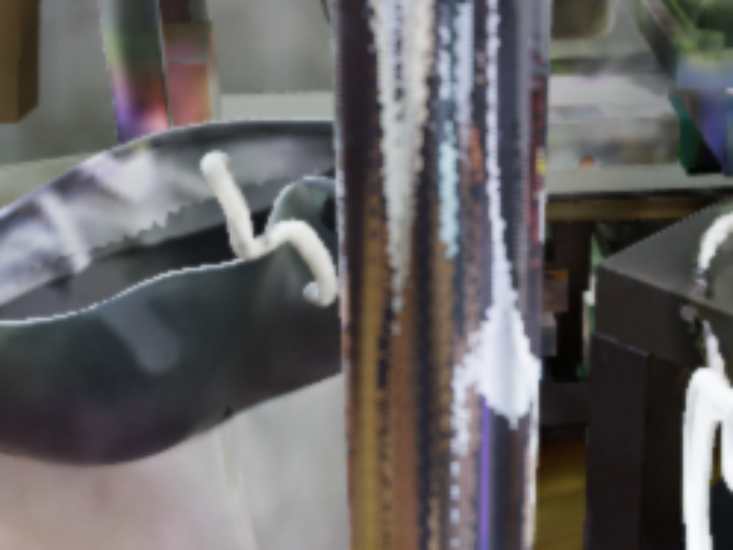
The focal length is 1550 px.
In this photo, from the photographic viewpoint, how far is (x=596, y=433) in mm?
1054

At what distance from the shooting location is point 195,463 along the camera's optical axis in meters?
1.08

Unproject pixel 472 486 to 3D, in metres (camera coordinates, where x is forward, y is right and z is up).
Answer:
(0.205, 0.014, -0.028)

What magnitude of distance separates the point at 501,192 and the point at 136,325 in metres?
0.85

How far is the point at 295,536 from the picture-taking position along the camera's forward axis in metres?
1.16

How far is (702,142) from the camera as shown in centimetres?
166.5

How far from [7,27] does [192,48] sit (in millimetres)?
208

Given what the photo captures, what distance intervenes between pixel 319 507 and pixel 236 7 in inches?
38.00

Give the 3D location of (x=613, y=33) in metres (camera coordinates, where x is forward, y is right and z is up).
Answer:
(1.686, 0.269, 0.264)

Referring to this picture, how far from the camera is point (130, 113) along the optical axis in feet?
4.93

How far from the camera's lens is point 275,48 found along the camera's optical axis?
2.02 metres

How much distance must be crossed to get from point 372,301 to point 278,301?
35.83 inches

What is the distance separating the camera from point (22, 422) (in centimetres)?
104.6

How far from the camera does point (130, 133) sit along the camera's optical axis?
151.1 centimetres

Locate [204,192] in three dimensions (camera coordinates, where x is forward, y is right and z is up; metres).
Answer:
(1.324, -0.132, 0.068)

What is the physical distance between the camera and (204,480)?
3.587ft

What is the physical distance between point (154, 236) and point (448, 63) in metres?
1.15
